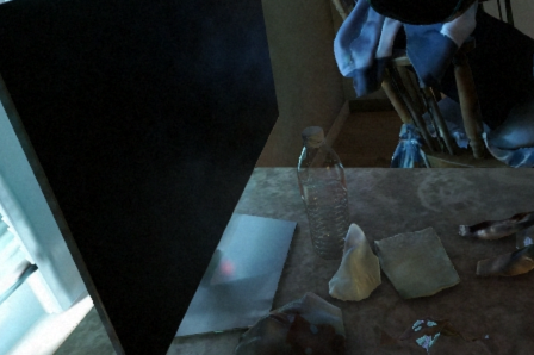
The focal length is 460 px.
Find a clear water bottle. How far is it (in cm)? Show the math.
Pixel: (327, 198)
Edges: (305, 206), (347, 198)
Size in pixels = √((347 - 305)² + (206 - 198)²) = 43 px
True size ≈ 5.8 cm
Depth = focal length × true size / size in pixels = 460 × 5.8 / 43 = 62.0 cm
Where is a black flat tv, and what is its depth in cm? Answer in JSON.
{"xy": [136, 95], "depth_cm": 42.5}
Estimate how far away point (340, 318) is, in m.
0.572
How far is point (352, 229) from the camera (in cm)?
59.1
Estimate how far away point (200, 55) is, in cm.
56.4
